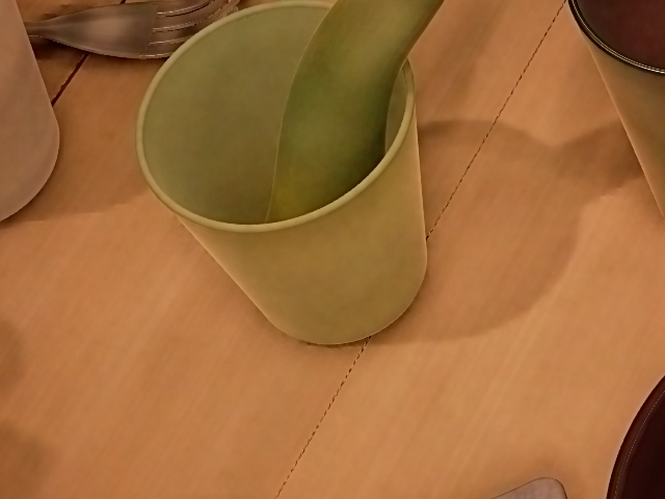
camera depth of point (267, 109) (inches) ... 24.8
sensor-to-point (461, 232) distance (inches) ... 25.5
point (138, 230) depth from viewpoint (inches) ... 26.7
true distance point (328, 104) to point (421, 296) (inches) ... 3.6
est. distance point (267, 109) to point (138, 230) (inches) ... 2.9
point (528, 272) to point (660, 340) dist (inches) ... 1.9
distance from camera to point (328, 104) (inches) ... 22.4
viewer distance to point (660, 340) (inches) ... 24.0
